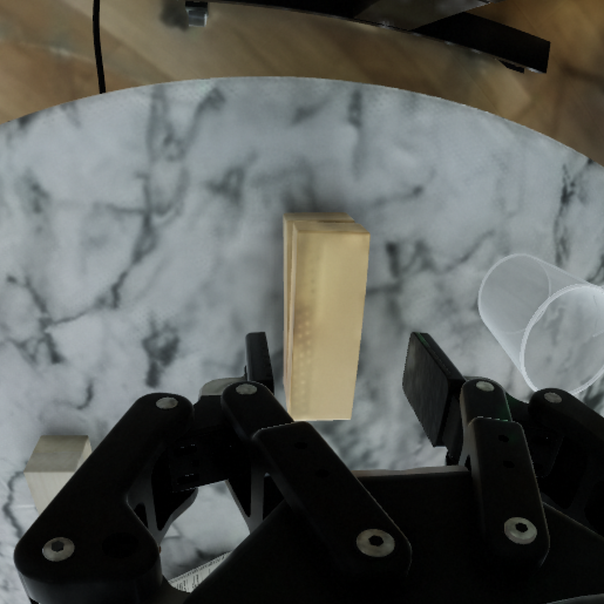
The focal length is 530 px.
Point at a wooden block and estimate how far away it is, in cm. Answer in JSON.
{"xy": [332, 256], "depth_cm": 17.2}
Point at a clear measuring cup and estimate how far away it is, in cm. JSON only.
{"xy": [547, 300], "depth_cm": 15.6}
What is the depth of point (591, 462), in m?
0.101
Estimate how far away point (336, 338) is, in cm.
18.7
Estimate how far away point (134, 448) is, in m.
0.102
